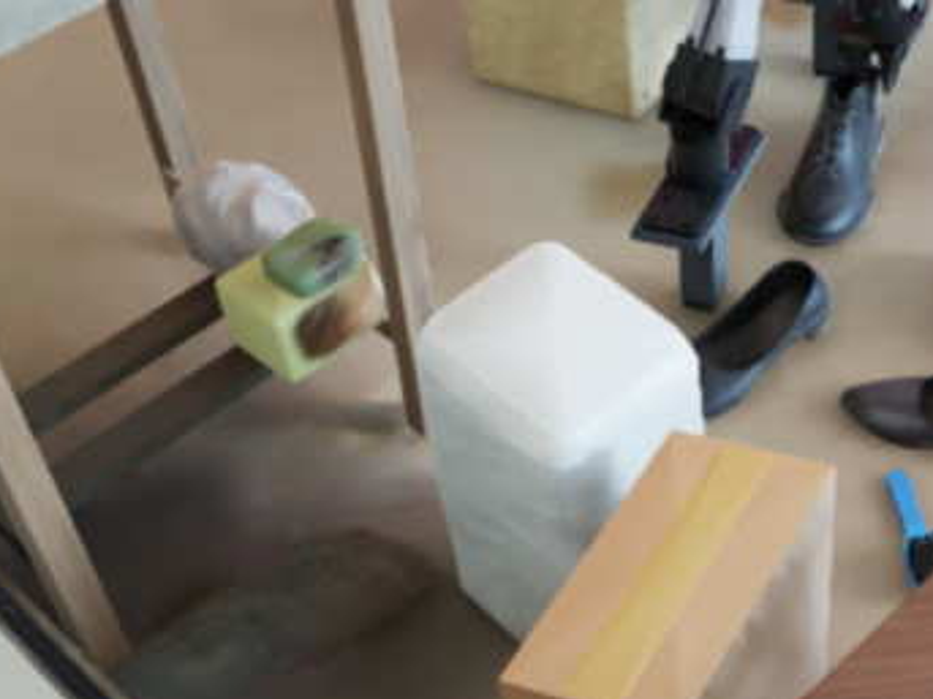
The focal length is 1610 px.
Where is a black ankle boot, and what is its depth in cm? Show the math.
Position in the image: (850, 145)
Opposite edges: (808, 138), (875, 164)
Span in the image = √((875 - 808)² + (164 - 138)²) = 72 px
Actual span ≈ 8.9 cm
Depth = focal length · actual span / span in the image = 1610 · 8.9 / 72 = 199.0 cm
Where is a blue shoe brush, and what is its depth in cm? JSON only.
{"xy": [920, 558], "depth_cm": 155.2}
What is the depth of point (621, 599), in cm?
121.4
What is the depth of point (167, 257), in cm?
205.8
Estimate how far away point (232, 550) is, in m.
1.694
